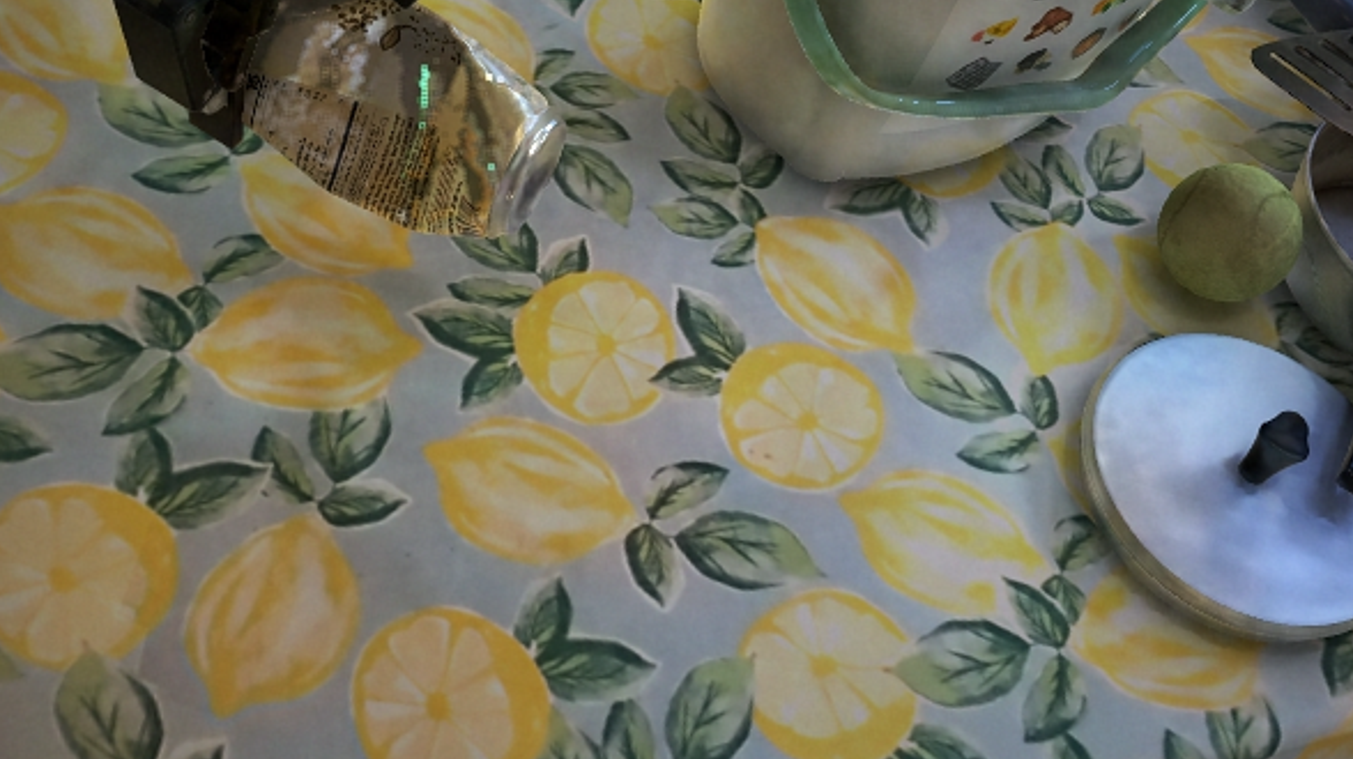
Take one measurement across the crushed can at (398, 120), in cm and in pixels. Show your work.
Physical size ~ 8.3 cm
Edges: (358, 206), (446, 19)
Apparent size = sqrt((446 - 358)**2 + (206 - 19)**2) = 207 px
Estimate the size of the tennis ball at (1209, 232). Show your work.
Physical size ~ 6.5 cm
Edges: (1157, 232), (1301, 232)
Apparent size = 1301 - 1157 = 144 px
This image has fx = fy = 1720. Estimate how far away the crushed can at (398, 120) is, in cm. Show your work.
Depth = focal length * physical size / apparent size = 1720 * 8.3 / 207 = 69.0 cm
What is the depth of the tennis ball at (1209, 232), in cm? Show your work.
Depth = focal length * physical size / apparent size = 1720 * 6.5 / 144 = 77.6 cm
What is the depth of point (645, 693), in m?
0.67
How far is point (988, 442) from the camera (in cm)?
77.7
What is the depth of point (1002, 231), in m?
0.86
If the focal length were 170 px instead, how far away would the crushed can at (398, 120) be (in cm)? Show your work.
Depth = focal length * physical size / apparent size = 170 * 8.3 / 207 = 6.8 cm
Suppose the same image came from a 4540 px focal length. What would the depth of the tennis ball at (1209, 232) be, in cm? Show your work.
Depth = focal length * physical size / apparent size = 4540 * 6.5 / 144 = 204.9 cm
